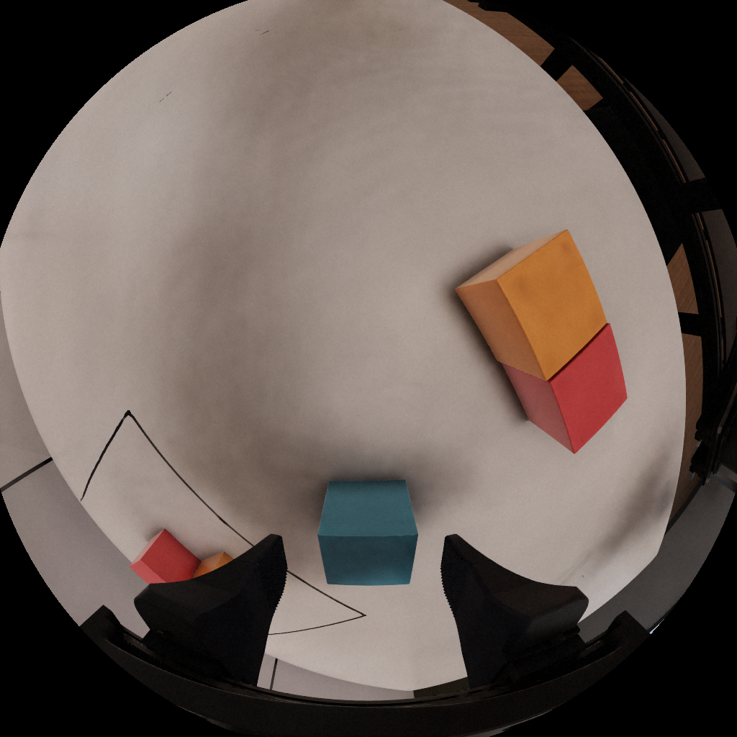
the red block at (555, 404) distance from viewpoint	83mm
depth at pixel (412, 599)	157mm
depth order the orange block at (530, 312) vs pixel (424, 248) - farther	pixel (424, 248)
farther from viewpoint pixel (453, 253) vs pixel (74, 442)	pixel (74, 442)
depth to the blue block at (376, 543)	92mm
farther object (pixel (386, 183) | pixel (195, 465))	pixel (195, 465)
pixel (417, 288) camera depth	111mm
